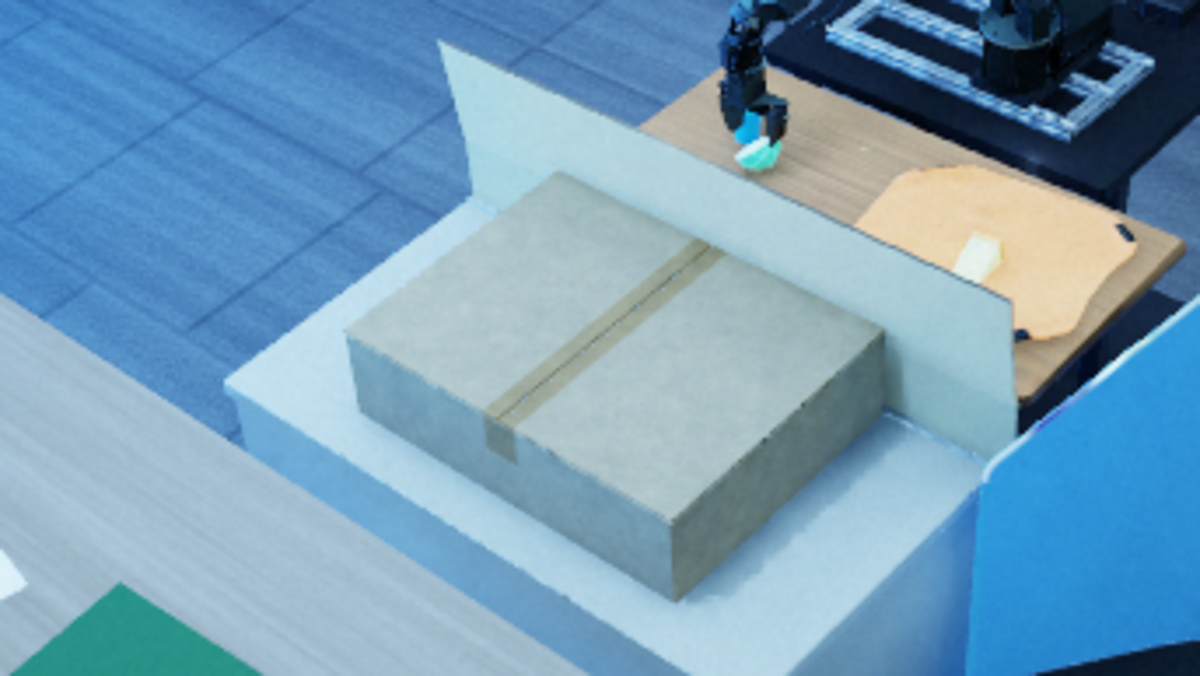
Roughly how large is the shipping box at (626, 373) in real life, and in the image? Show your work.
Actual span ≈ 52.5 cm
Opposite edges: (435, 259), (807, 482)
Span in the image = √((807 − 435)² + (482 − 259)²) = 434 px
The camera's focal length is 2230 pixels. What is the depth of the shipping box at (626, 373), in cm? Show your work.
Depth = focal length × actual span / span in the image = 2230 × 52.5 / 434 = 269.8 cm
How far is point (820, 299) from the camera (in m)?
2.58
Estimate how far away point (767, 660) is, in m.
2.37
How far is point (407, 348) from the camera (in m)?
2.59
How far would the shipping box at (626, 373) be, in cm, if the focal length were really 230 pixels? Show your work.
Depth = focal length × actual span / span in the image = 230 × 52.5 / 434 = 27.8 cm
